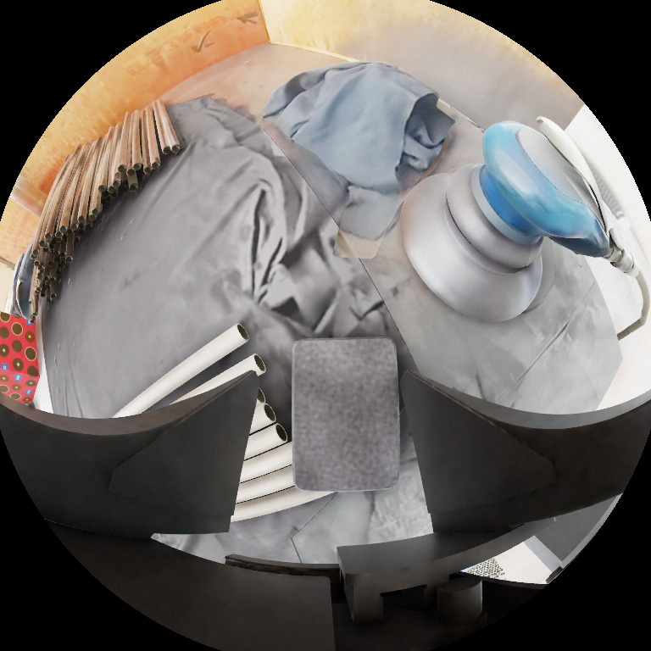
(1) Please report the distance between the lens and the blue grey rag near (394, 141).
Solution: 14.0 cm.
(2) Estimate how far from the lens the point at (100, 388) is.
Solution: 16.0 cm.
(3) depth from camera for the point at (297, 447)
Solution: 11.5 cm.
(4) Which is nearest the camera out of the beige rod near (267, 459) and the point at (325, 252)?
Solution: The beige rod near (267, 459).
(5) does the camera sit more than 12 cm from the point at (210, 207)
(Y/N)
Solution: Y.
